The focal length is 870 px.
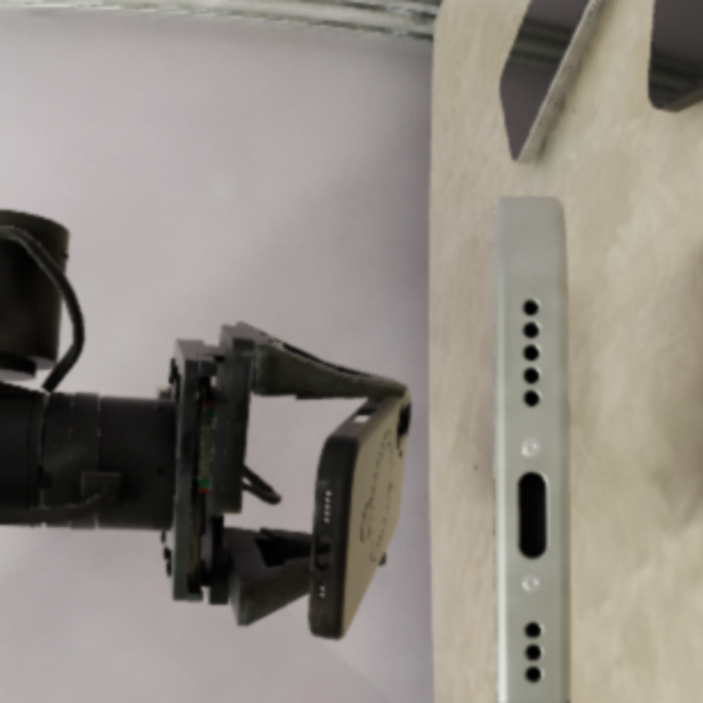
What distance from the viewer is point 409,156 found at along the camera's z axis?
0.75 m

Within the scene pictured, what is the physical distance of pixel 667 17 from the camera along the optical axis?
0.25 metres

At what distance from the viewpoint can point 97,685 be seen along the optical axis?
22.45 inches

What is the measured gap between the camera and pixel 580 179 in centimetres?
34.8

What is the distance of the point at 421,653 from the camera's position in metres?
0.61

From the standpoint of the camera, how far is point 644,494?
0.27 meters

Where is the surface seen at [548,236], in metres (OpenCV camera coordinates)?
(0.020, -0.012, 0.087)

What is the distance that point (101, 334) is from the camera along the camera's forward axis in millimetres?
660

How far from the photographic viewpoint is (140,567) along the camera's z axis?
1.981 ft

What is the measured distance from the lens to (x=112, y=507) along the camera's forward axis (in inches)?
13.14

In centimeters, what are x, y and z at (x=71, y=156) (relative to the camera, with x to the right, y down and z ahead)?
(-24.1, -16.4, 70.9)

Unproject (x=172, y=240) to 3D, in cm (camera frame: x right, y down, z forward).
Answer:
(-14.6, -8.9, 69.4)
